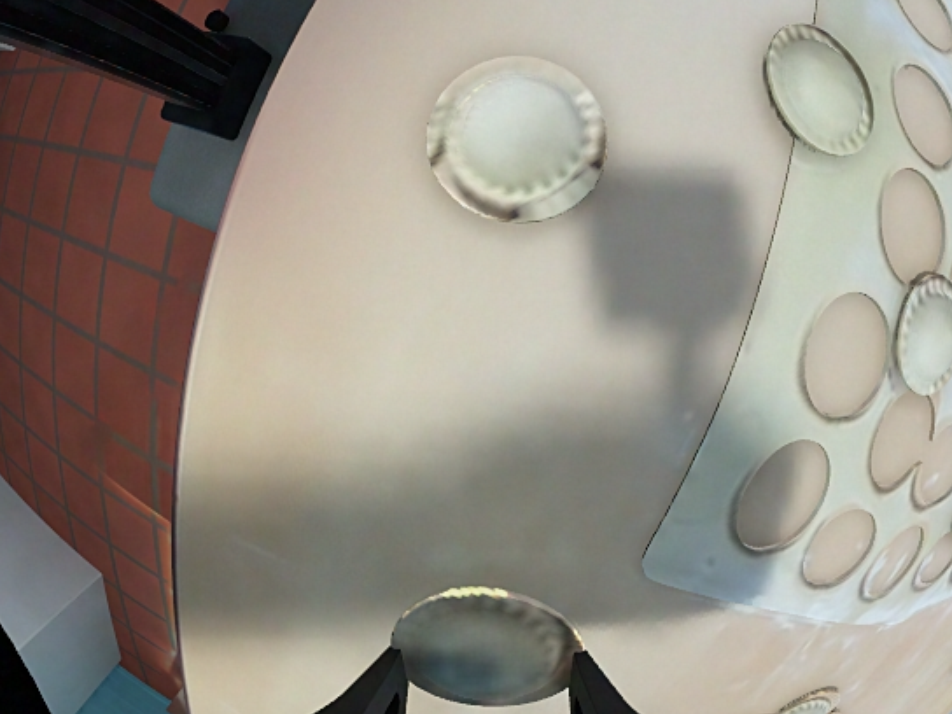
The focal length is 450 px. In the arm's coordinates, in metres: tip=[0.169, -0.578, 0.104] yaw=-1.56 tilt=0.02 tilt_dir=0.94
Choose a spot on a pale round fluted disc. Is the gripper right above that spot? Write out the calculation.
Pale round fluted disc: pixel (830, 104)
Spot straight below the gripper: (493, 576)
Error right in the picture ≈ 0.103 m
Error up in the picture ≈ 0.161 m
Picture right, in the arm's axes = (cos(yaw), sin(yaw)) = (cos(-1.56), sin(-1.56)) = (0.011, -1.000)
Picture up, in the arm's axes = (-sin(yaw), cos(yaw)) = (1.000, 0.011)
Move = error right × picture right + error up × picture up = 0.103 × (0.011, -1.000) + 0.161 × (1.000, 0.011) = (0.162, -0.101) m
New position = tip + move = (0.169, -0.578) + (0.162, -0.101) = (0.331, -0.679) m
Length of the move = √(0.162² + (-0.101)²) = 0.191 m
Lined up (within 0.02 m)? 0.191 ≥ 0.02, so no
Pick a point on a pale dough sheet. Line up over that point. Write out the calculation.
Pale dough sheet: pixel (744, 427)
Spot straight below the gripper: (493, 576)
Error right in the picture ≈ 0.081 m
Error up in the picture ≈ 0.056 m
Picture right, in the arm's axes = (cos(yaw), sin(yaw)) = (cos(-1.56), sin(-1.56)) = (0.011, -1.000)
Picture up, in the arm's axes = (-sin(yaw), cos(yaw)) = (1.000, 0.011)
Move = error right × picture right + error up × picture up = 0.081 × (0.011, -1.000) + 0.056 × (1.000, 0.011) = (0.057, -0.080) m
New position = tip + move = (0.169, -0.578) + (0.057, -0.080) = (0.226, -0.658) m
Length of the move = √(0.057² + (-0.080)²) = 0.098 m
Already lined up (within 0.02 m)? 0.098 ≥ 0.02, so no
